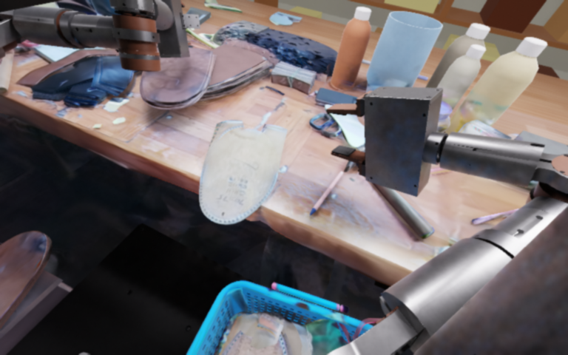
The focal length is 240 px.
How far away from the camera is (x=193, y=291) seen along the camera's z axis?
677 mm

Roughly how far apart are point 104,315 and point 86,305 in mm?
61

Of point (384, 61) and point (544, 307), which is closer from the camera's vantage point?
point (544, 307)

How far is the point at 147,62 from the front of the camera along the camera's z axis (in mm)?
370

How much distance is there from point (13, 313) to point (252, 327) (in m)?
0.552

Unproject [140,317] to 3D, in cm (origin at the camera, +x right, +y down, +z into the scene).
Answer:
(-37.2, 36.3, 62.4)

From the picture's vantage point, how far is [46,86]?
59.7 centimetres

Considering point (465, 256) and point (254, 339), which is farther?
point (254, 339)

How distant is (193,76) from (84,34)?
0.806 ft

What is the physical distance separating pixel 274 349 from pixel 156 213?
88.0cm

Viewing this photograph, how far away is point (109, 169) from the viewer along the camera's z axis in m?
1.068

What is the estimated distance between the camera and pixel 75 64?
2.189 ft

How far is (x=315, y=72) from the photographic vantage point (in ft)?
2.413

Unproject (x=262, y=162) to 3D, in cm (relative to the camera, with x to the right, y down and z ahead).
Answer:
(-4.5, -3.3, 51.8)

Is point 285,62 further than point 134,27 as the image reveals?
Yes

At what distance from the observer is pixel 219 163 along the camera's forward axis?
19.84 inches

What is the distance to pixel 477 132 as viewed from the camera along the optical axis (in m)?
0.578

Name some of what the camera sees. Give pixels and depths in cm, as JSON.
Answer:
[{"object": "cream rounded panel", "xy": [256, 162], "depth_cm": 51.6}, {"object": "beige flat scraps", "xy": [254, 324], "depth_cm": 47.0}, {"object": "orange bottle", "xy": [351, 32], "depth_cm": 64.9}, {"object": "light blue container", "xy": [412, 38], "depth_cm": 56.2}]
